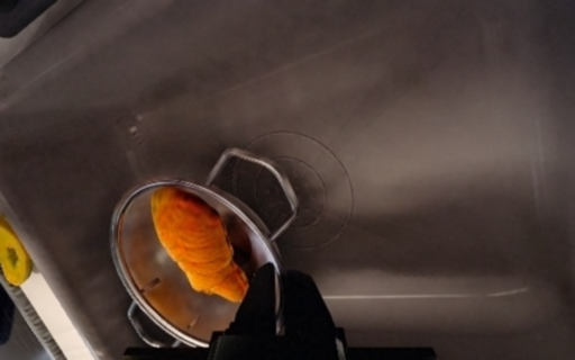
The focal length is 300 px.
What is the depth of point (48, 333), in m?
0.196
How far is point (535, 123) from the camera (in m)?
0.103
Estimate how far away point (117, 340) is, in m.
0.172
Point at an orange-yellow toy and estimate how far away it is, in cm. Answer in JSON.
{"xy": [194, 245], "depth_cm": 12.2}
